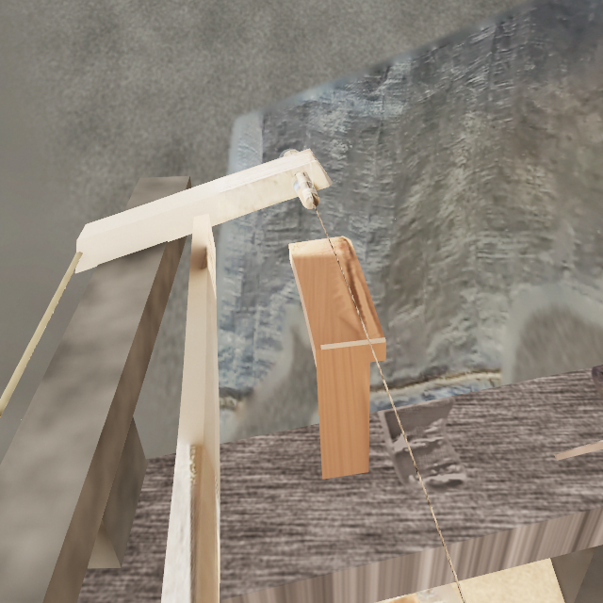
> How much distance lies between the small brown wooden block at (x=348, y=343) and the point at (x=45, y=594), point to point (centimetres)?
24.7 cm
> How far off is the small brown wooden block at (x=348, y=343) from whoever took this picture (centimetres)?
46.5 cm
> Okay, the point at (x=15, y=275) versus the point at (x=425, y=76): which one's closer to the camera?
The point at (x=425, y=76)
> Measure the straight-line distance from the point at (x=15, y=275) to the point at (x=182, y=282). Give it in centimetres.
27.8 cm
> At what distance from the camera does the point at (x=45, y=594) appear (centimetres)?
34.2 cm
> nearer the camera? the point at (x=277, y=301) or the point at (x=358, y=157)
The point at (x=358, y=157)
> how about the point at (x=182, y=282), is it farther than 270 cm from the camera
No
